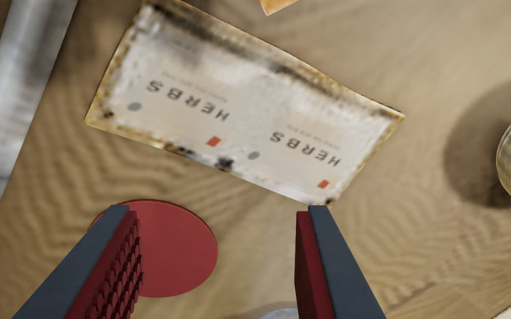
<question>How much reach is still needed along the approach axis to get level with the white rectangular packet at pixel (250,124), in millimetres? Digits only.</question>
<answer>153</answer>
<question>How far are you from point (31,14)? Measure from the fingertips. Use millimetres. Digits only.</question>
<answer>177</answer>
<question>Looking at the image, how far left or right of the fingertips is point (278,173), in millimetres?</question>
<answer>right by 23</answer>
<question>How far sideways must you move the gripper to be aligned with the white rectangular packet at pixel (250,124), in millimetres?</question>
<answer>right by 6</answer>
<question>Left or right of the gripper: point (145,78)?</question>
<answer>left</answer>
<question>In the image, to point at point (145,78), up or down for the end effector?</question>
<answer>up</answer>
<question>Would point (278,173) remain out ahead of the end effector after it moves 100 mm forward? Answer yes or no.</question>
<answer>Yes.</answer>
